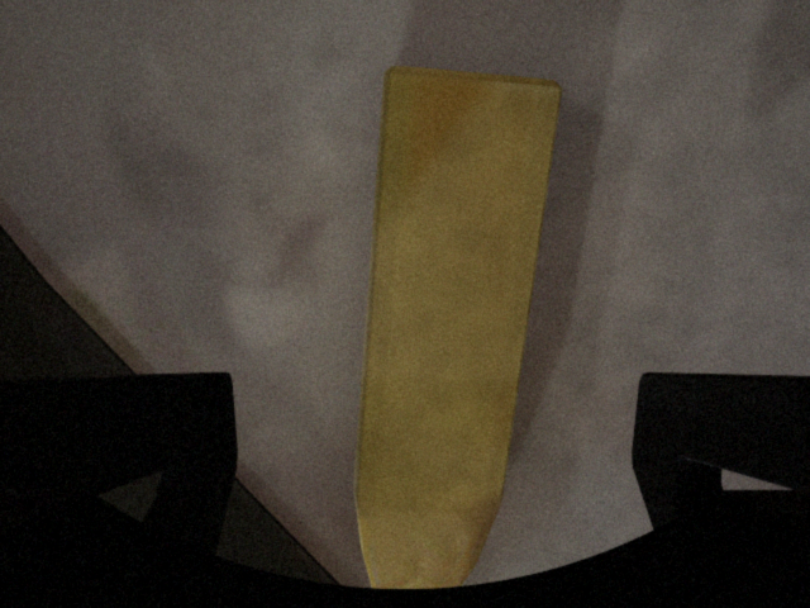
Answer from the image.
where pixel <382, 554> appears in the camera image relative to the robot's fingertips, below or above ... Below
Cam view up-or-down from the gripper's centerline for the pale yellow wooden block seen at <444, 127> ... Up
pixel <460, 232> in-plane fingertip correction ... Right: 0.4 centimetres; up: 2.4 centimetres
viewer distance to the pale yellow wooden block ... 9.9 centimetres
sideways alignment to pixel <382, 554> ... Left: 0.8 centimetres
